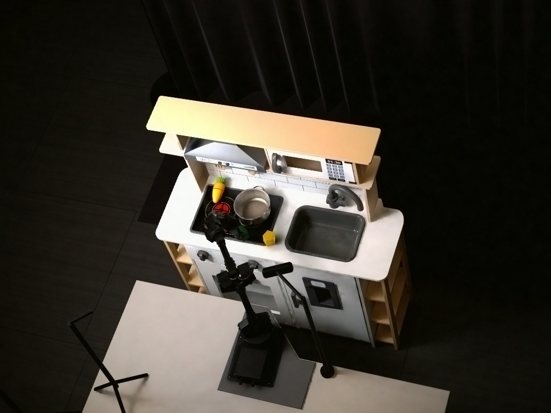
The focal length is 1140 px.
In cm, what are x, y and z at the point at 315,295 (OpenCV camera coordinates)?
(13.4, 29.8, 381.1)

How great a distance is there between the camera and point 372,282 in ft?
12.401

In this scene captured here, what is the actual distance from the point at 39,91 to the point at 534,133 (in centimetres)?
213.2

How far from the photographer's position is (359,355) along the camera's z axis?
13.288ft

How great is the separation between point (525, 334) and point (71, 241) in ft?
5.913

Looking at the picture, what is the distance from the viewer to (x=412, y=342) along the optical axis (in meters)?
4.042

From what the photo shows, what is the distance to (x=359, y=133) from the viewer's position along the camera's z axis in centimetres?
338.7

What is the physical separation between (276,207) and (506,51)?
100.4 cm

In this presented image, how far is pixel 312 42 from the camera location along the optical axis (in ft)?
14.061

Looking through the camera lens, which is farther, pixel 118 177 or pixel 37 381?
pixel 118 177

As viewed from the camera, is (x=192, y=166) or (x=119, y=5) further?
(x=119, y=5)

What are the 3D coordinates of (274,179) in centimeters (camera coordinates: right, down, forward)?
(-0.4, -9.0, 378.8)

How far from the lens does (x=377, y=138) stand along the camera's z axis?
11.039 feet

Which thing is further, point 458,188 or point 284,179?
point 458,188

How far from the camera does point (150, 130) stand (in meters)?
4.762

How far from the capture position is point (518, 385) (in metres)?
3.888

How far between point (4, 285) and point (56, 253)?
0.236m
